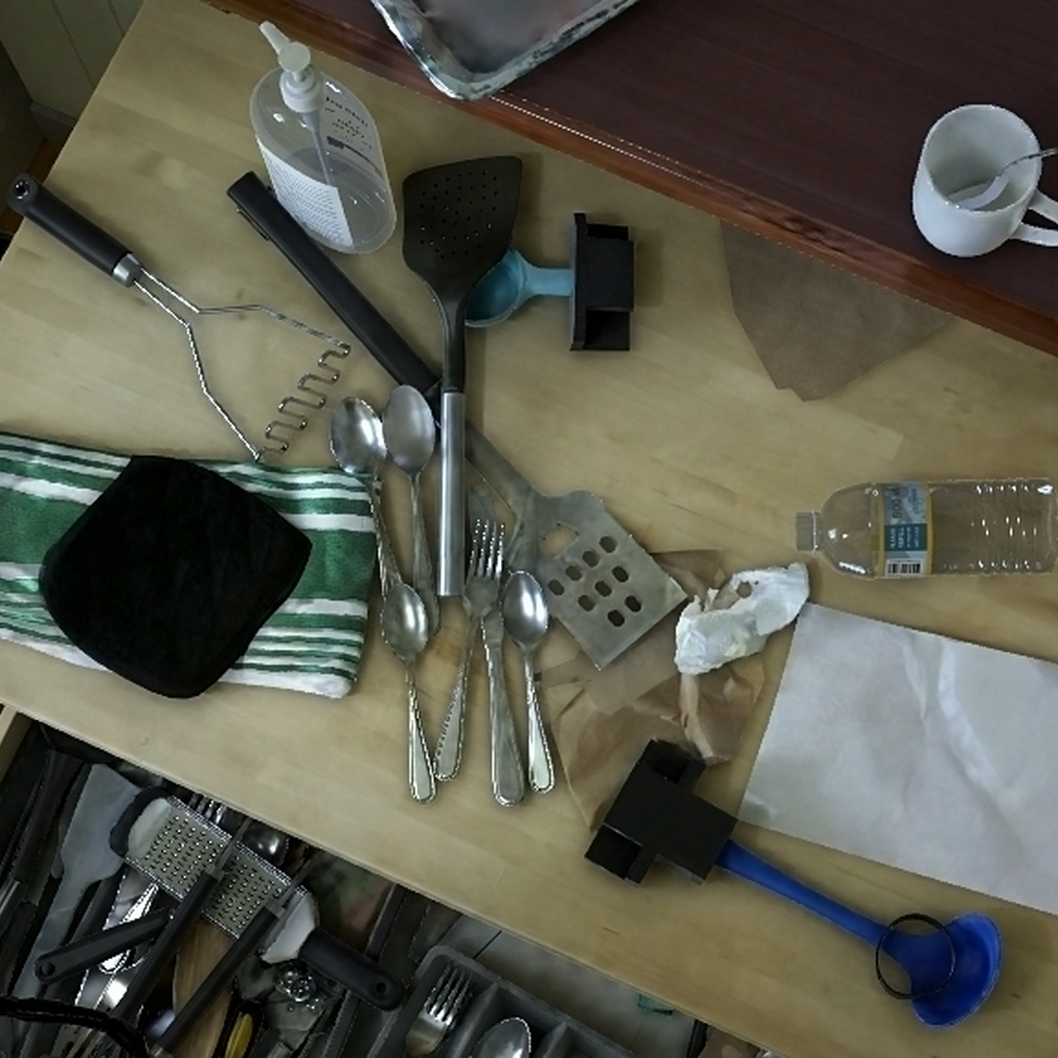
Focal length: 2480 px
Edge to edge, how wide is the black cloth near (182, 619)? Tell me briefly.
About 16 cm, judging by the image.

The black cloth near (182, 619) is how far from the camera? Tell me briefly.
I'd say 184 cm.

